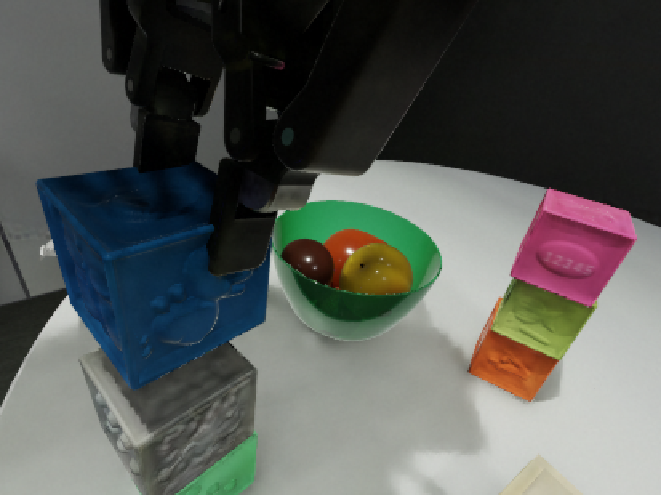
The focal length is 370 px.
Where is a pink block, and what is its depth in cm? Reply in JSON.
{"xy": [576, 241], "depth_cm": 23.8}
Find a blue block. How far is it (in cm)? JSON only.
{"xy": [143, 322], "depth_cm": 11.2}
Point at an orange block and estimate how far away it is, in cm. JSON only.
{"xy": [525, 374], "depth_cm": 30.4}
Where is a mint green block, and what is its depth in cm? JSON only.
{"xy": [210, 490], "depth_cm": 19.6}
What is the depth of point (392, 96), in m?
0.086
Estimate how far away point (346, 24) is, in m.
0.072
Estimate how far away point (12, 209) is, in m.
1.129
